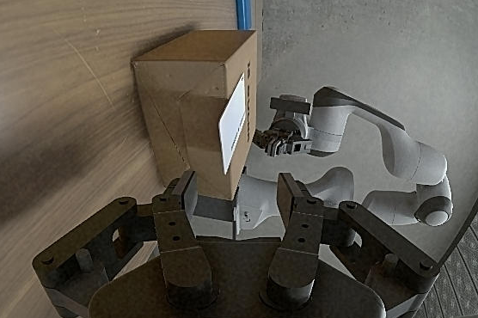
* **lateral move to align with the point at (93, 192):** Left: 11 cm
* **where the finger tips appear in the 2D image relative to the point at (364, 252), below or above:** Above
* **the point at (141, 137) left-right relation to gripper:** Left
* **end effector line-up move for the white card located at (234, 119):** Left: 0 cm, up: 3 cm
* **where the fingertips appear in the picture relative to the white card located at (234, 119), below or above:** Below
